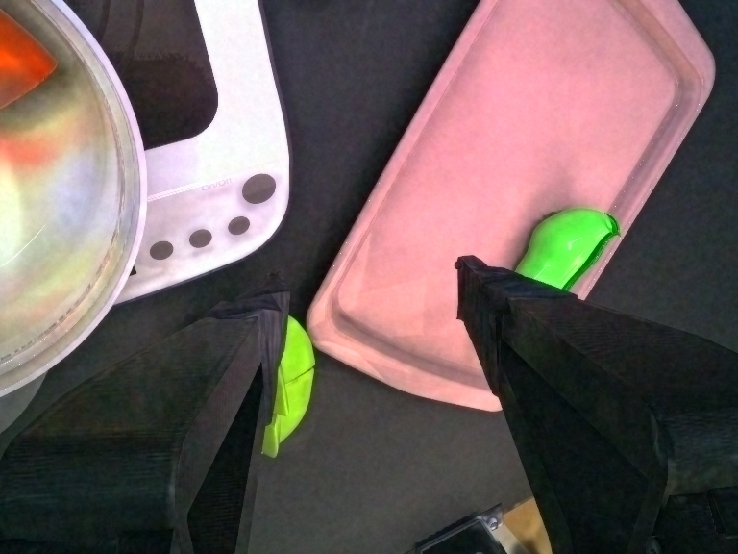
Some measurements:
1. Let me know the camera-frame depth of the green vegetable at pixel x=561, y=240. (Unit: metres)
0.323
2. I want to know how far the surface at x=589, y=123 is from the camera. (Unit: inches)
13.1
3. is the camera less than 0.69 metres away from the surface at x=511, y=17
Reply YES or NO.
YES.
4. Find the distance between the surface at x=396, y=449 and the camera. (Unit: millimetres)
366
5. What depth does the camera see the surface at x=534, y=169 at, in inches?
12.9
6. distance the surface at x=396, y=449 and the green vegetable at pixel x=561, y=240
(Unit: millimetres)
143
